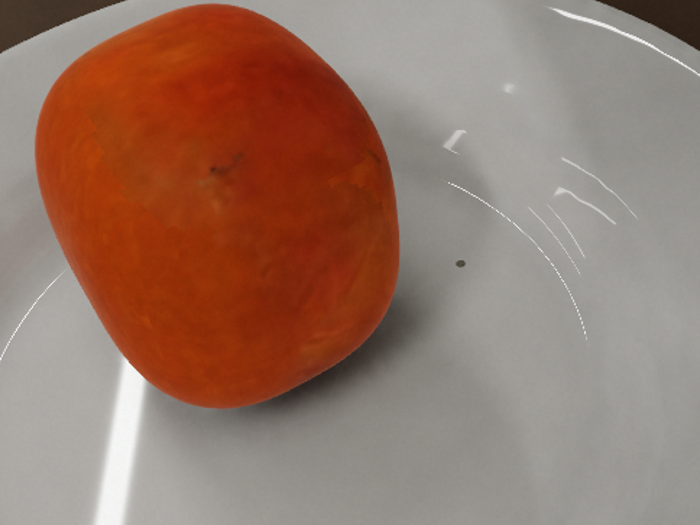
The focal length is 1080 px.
Depth of point (300, 120) from the viewer? In centimetres, please. 17.7 centimetres
Camera-to-point (339, 87) range? In centimetres, please. 18.7 centimetres
Guess how far the orange fruit at (198, 158) is from the lens. In centimetres, please. 17.2 centimetres
